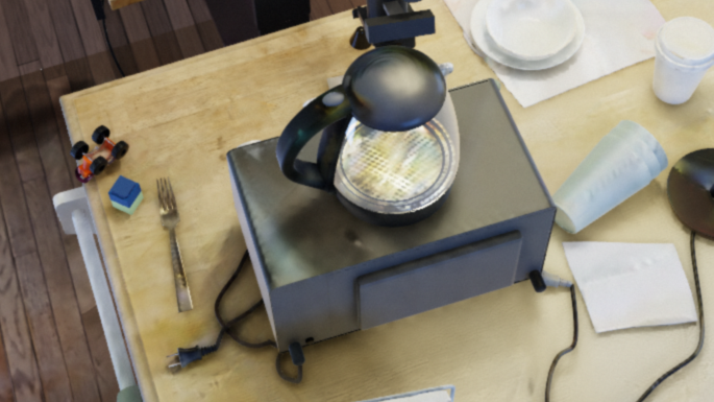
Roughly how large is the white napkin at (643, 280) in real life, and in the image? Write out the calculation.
Actual size ≈ 14.4 cm
Endpoints: (578, 287), (685, 276)
Size in the image = sqrt((685 - 578)^2 + (287 - 276)^2) = 108 px
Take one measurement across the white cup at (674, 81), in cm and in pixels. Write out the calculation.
Actual size ≈ 6.1 cm
Endpoints: (653, 75), (695, 88)
Size in the image = sqrt((695 - 653)^2 + (88 - 75)^2) = 44 px
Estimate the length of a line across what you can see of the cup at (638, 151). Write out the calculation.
Actual size ≈ 8.6 cm
Endpoints: (616, 127), (659, 174)
Size in the image = sqrt((659 - 616)^2 + (174 - 127)^2) = 64 px
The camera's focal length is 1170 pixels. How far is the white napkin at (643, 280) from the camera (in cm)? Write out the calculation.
Distance from the camera = focal length * actual size / size in the image = 1170 * 14.4 / 108 = 156.0 cm
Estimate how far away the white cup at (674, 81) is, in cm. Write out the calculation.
Distance from the camera = focal length * actual size / size in the image = 1170 * 6.1 / 44 = 162.2 cm
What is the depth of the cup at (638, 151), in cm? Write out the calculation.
Distance from the camera = focal length * actual size / size in the image = 1170 * 8.6 / 64 = 157.2 cm
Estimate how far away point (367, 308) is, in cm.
143.4
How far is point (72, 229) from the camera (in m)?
1.811
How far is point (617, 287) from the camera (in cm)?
154.7
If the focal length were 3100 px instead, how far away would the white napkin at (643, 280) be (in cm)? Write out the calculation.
Distance from the camera = focal length * actual size / size in the image = 3100 * 14.4 / 108 = 413.3 cm
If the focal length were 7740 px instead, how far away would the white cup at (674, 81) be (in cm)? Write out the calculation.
Distance from the camera = focal length * actual size / size in the image = 7740 * 6.1 / 44 = 1073.0 cm
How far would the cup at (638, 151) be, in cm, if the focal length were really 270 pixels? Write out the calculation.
Distance from the camera = focal length * actual size / size in the image = 270 * 8.6 / 64 = 36.3 cm
